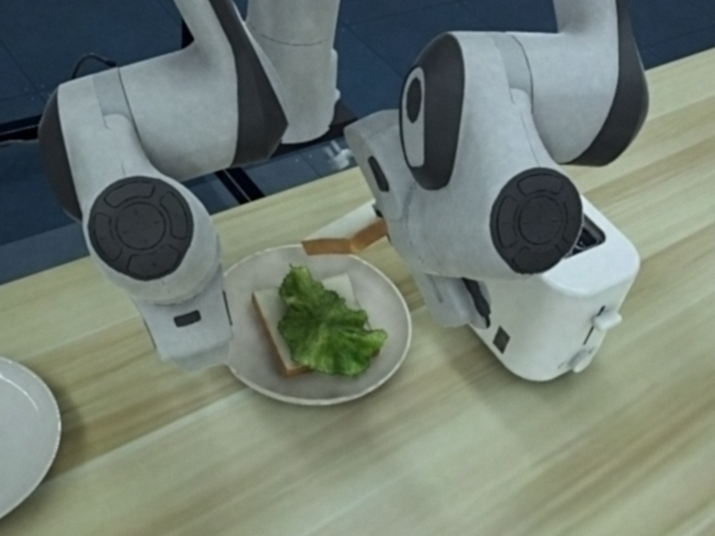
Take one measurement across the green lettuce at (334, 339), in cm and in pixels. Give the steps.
Actual size ≈ 12.0 cm
Opposite edges: (280, 298), (369, 366)
Apparent size = √((369 − 280)² + (366 − 298)²) = 112 px
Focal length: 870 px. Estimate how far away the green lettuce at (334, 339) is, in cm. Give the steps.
Depth = focal length × actual size ÷ apparent size = 870 × 12.0 ÷ 112 = 93.2 cm
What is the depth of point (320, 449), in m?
0.855
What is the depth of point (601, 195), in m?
1.244
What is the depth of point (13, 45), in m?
2.357
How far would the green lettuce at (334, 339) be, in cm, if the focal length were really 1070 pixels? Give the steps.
Depth = focal length × actual size ÷ apparent size = 1070 × 12.0 ÷ 112 = 114.6 cm
